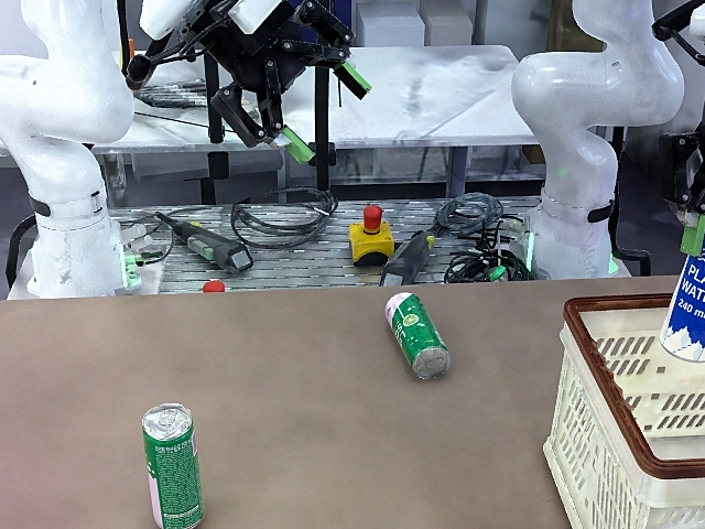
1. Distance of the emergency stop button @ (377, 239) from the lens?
I'd estimate 1.58 metres.
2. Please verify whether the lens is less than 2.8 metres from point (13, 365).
yes
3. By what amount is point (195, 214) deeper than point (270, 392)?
About 0.65 metres.
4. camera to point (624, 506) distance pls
The depth is 0.81 metres.
